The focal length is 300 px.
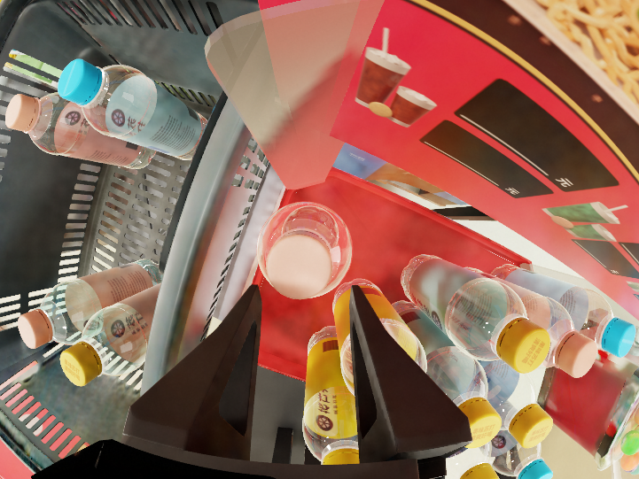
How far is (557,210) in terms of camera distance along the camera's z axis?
79 mm

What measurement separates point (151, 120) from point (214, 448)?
23.7 cm

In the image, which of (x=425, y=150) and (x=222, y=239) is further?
(x=222, y=239)

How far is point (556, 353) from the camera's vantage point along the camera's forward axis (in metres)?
0.15

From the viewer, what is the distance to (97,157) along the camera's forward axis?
24.2 centimetres

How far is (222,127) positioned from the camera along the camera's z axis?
9.8 centimetres

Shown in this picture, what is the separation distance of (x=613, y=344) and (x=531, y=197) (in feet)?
0.63

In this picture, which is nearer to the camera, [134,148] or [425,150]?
[425,150]

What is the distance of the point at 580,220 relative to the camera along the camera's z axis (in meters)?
0.07

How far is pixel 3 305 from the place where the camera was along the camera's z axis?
0.21 m

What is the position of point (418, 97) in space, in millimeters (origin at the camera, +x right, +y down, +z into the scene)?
(25, -35, 66)

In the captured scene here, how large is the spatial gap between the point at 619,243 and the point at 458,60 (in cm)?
9.2

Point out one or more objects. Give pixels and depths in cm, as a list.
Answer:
- blue capped bottle [129, 99]: 17.0 cm

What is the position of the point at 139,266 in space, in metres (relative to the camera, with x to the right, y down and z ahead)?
(-0.216, 0.032, 0.311)

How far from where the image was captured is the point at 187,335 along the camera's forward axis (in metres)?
0.22

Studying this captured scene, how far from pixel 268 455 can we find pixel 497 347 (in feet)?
3.46

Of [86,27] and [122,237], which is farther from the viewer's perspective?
[122,237]

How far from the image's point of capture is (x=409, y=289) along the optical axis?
303 millimetres
